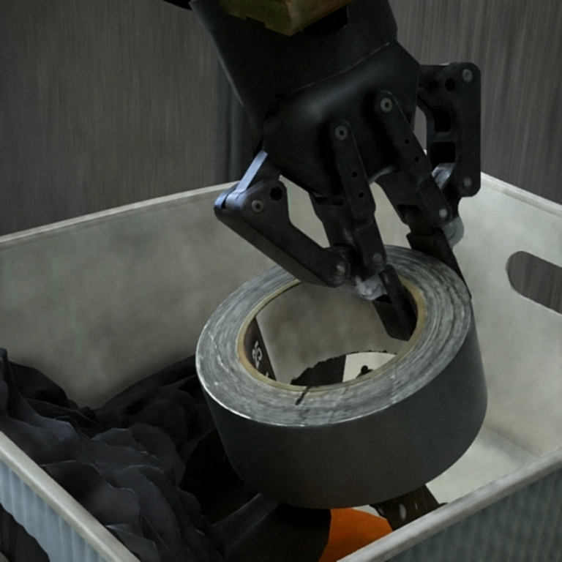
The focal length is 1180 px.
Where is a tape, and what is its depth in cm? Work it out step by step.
Pixel: (252, 360)
Edge pixels: (208, 406), (480, 354)
Span in pixels = √((480 − 208)² + (406 − 354)²) = 277 px
Actual span ≈ 11.5 cm
Distance from the camera = focal length × actual span / span in pixels = 1180 × 11.5 / 277 = 49.0 cm
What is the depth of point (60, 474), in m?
0.420
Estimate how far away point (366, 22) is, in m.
0.465
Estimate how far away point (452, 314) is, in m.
0.494
